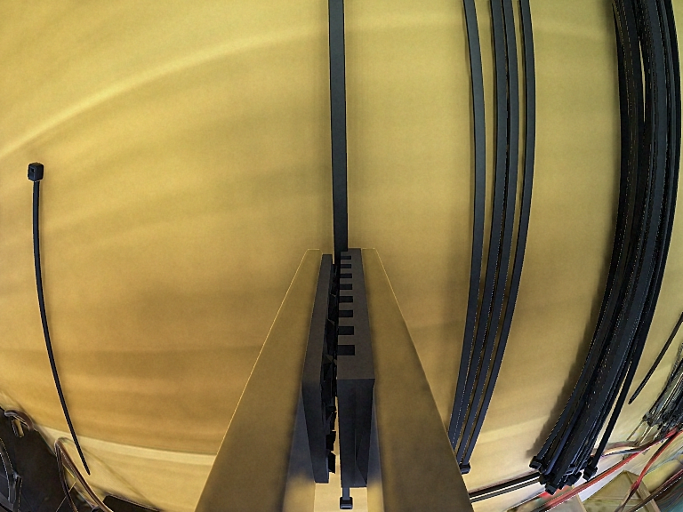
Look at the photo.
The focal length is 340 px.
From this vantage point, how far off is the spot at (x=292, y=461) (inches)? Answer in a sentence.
That's 1.0 inches.
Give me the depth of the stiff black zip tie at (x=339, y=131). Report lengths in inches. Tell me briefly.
Close to 2.3 inches.
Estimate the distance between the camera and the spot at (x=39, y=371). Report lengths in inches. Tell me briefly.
4.3 inches or so.
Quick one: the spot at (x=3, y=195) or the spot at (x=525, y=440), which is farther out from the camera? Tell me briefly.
The spot at (x=525, y=440), by depth.
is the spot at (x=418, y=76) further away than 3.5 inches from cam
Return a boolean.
false
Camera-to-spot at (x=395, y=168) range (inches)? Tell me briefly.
Looks like 3.1 inches.
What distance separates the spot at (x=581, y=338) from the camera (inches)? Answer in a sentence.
The spot at (x=581, y=338) sits about 3.9 inches away.
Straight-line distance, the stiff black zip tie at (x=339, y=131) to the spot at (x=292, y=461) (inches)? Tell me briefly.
~2.1 inches
